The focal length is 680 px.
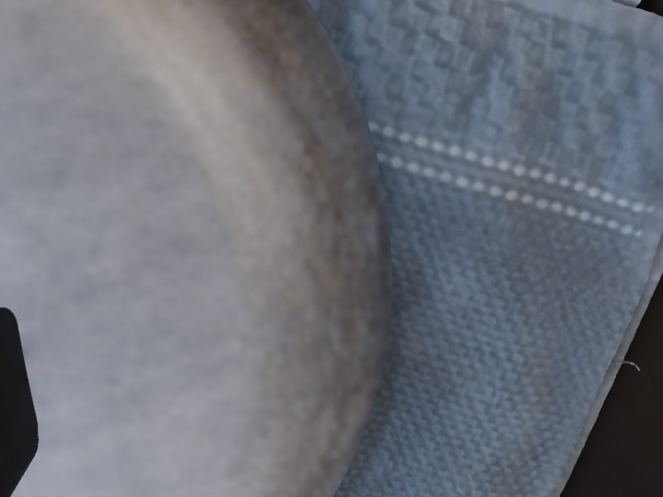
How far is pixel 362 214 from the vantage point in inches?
6.36

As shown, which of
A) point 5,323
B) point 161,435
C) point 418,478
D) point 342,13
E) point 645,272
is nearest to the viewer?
point 5,323

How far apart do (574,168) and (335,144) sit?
10.4cm

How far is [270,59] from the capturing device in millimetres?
145

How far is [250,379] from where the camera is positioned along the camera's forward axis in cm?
15.7

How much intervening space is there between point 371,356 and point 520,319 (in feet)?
0.282

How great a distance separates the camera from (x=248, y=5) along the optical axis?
0.144m

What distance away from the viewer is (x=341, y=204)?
15.6 cm

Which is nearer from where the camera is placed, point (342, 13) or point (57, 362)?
point (57, 362)

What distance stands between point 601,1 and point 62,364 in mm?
183

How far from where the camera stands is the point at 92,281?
0.149m

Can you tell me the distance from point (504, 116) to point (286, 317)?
0.105m

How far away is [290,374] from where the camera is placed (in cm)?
15.9

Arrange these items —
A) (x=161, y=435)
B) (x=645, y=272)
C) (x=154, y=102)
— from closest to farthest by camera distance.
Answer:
(x=154, y=102) < (x=161, y=435) < (x=645, y=272)

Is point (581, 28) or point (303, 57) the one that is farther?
point (581, 28)

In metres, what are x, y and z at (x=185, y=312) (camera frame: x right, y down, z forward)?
(-0.033, 0.014, 0.151)

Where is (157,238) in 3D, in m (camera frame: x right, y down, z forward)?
(-0.037, -0.002, 0.146)

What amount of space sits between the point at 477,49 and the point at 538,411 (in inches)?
5.27

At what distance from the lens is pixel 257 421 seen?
0.161m

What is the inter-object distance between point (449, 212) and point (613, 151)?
56mm

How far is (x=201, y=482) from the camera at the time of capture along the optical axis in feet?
0.539

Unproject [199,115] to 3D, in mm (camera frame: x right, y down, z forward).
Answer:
(-27, -27, 140)

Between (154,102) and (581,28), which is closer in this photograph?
(154,102)
